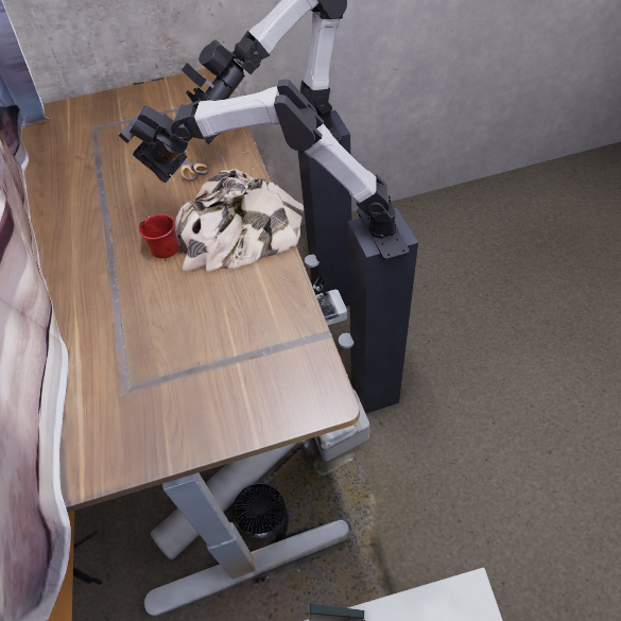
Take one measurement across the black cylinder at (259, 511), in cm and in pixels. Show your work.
Real size: about 17.3 cm
Edge pixels: (259, 483), (259, 537)
Size in the image = 537 - 483 = 54 px
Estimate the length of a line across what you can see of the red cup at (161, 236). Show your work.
Real size: about 11.5 cm
Edge pixels: (151, 215), (171, 256)
Size in the image = sqrt((171 - 151)^2 + (256 - 215)^2) = 46 px
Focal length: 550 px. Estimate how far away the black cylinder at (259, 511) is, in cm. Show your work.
Distance = focal length * real size / size in the image = 550 * 17.3 / 54 = 176.2 cm
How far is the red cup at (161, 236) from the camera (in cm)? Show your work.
Distance = focal length * real size / size in the image = 550 * 11.5 / 46 = 137.5 cm
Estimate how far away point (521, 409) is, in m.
2.027
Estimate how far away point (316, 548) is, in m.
1.748
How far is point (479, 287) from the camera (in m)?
2.392
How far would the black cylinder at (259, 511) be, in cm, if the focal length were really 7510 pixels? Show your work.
Distance = focal length * real size / size in the image = 7510 * 17.3 / 54 = 2406.0 cm
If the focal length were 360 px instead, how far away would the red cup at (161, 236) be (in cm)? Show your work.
Distance = focal length * real size / size in the image = 360 * 11.5 / 46 = 90.0 cm
